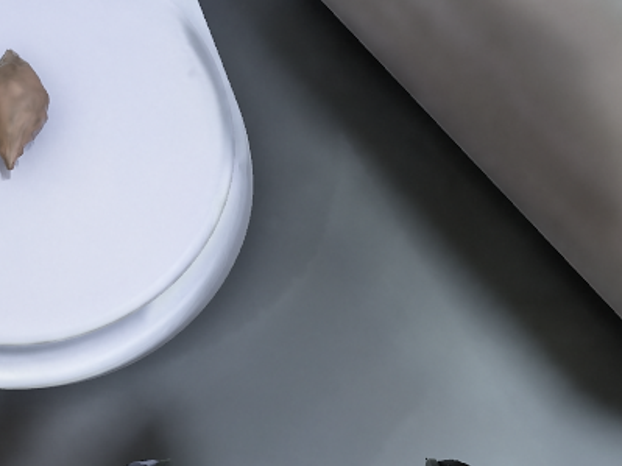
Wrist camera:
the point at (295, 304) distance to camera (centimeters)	26.6
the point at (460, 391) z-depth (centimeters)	25.7
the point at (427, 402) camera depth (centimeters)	25.4
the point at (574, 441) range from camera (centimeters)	25.2
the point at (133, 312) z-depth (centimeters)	23.1
